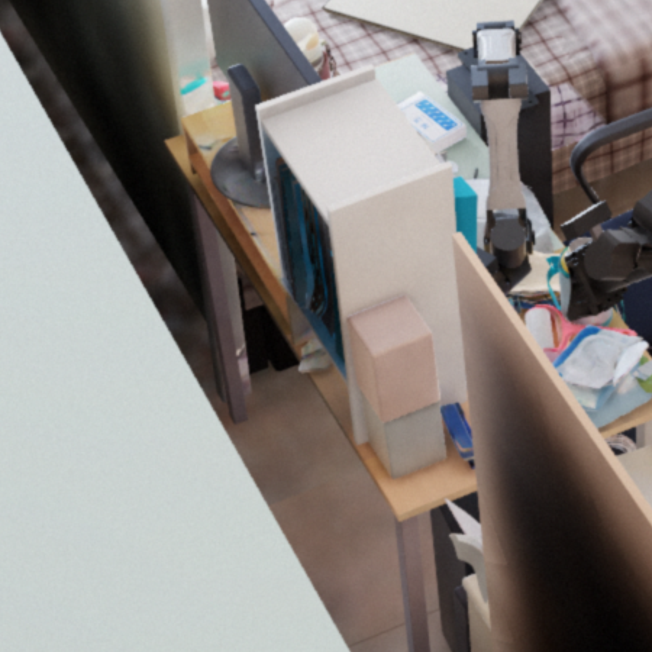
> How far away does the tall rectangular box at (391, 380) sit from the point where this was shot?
3.43 m
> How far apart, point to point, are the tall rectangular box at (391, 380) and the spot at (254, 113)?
0.60 m
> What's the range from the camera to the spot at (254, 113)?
3.79 m
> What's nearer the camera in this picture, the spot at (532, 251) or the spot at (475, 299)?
The spot at (475, 299)
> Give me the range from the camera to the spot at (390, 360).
3.40 m
